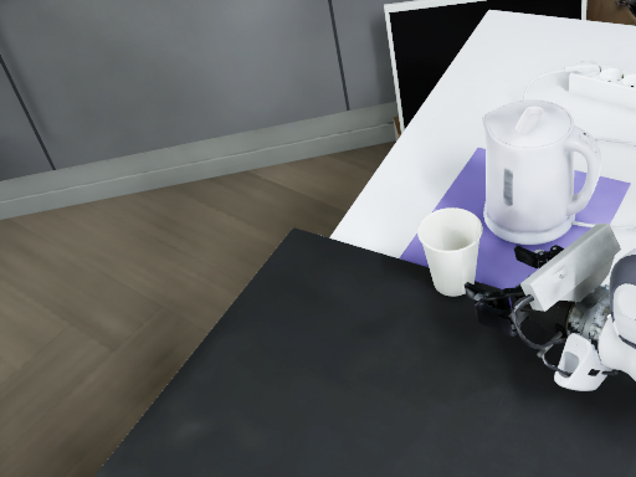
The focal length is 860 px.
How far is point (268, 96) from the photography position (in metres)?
2.554

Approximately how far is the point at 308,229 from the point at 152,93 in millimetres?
602

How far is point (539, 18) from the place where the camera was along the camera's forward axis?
69.31 inches

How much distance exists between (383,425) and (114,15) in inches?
63.50

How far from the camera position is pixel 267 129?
8.701 feet

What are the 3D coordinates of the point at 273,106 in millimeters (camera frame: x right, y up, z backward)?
(-132, 396, -2580)

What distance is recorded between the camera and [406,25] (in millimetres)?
2312

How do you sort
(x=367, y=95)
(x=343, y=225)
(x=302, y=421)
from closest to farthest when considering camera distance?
(x=302, y=421), (x=343, y=225), (x=367, y=95)

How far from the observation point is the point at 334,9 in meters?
2.386

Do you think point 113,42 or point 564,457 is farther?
point 113,42

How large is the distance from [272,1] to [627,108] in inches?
45.48

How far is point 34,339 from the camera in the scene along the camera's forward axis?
2.355 m

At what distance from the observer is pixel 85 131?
2.567 m

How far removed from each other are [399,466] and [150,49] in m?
1.671

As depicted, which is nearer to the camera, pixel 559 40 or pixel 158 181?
pixel 559 40

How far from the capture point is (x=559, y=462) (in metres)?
1.028

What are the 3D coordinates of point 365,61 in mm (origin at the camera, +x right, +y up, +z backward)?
(139, 516, -2509)
